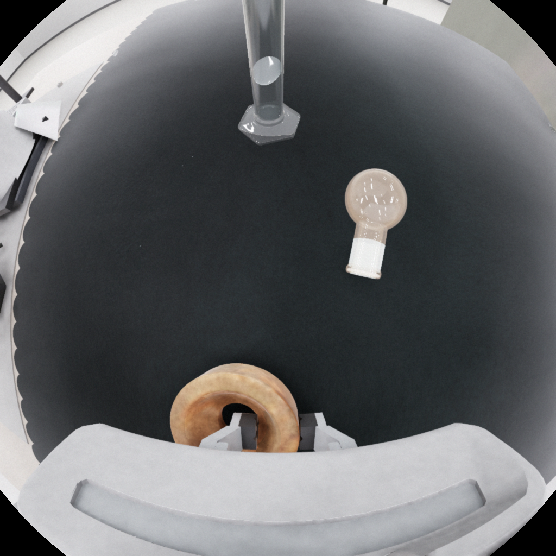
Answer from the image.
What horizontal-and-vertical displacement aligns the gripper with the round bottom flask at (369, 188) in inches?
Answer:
Shift 2.4 inches right and 5.9 inches up.
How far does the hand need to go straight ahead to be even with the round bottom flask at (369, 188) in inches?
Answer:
Looks like 0.6 inches.
